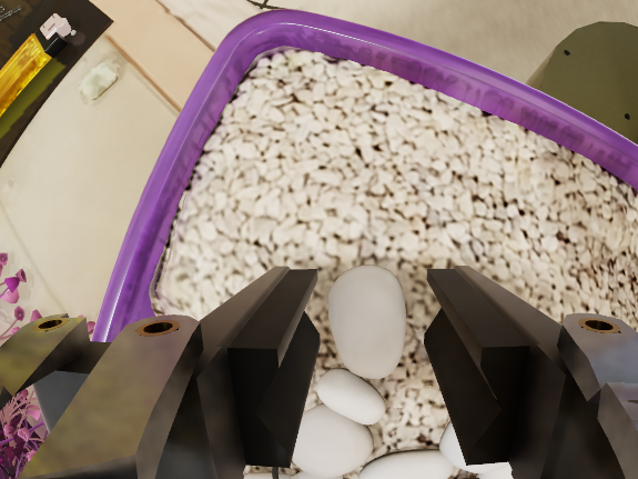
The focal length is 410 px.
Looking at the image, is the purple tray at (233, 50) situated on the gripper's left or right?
The purple tray at (233, 50)? left.
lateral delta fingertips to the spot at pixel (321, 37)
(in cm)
Around 1.6 cm to the left.
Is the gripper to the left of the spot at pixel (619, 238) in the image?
yes
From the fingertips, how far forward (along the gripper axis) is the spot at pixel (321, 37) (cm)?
2.8 cm ahead.
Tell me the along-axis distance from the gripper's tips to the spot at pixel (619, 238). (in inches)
1.0 in.
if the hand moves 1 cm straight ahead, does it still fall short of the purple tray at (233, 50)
yes
